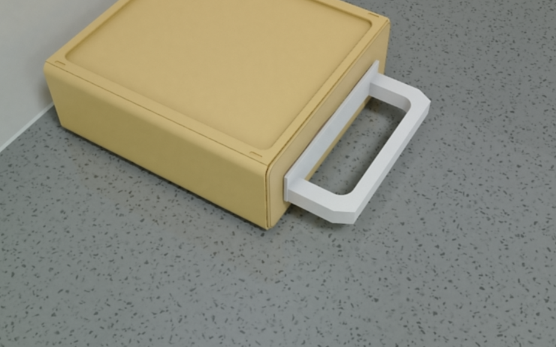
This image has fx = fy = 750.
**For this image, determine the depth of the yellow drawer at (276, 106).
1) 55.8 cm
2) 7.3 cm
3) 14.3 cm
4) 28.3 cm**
1

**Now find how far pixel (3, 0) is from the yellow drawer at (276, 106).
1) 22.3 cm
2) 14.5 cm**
1

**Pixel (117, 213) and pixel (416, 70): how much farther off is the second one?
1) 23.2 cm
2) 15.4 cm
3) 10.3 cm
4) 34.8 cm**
3

